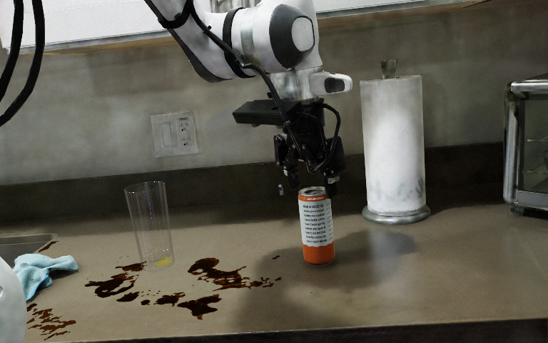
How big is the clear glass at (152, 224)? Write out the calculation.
Physical size ≈ 17.2 cm
Edges: (143, 182), (163, 269)
Size in the image = √((163 - 143)² + (269 - 182)²) = 89 px
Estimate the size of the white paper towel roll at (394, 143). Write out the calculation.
Physical size ≈ 28.5 cm
Edges: (390, 78), (399, 215)
Size in the image = √((399 - 390)² + (215 - 78)²) = 137 px
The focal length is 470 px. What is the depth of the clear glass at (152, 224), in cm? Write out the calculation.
Distance = focal length · physical size / size in the image = 470 · 17.2 / 89 = 90.8 cm
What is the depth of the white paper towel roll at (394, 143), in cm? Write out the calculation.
Distance = focal length · physical size / size in the image = 470 · 28.5 / 137 = 97.8 cm
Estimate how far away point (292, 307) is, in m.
0.706
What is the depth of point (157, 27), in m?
0.864
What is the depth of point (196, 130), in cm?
125.1
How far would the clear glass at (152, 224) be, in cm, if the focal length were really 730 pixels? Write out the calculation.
Distance = focal length · physical size / size in the image = 730 · 17.2 / 89 = 141.1 cm
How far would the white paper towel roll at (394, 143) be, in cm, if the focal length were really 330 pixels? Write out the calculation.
Distance = focal length · physical size / size in the image = 330 · 28.5 / 137 = 68.6 cm
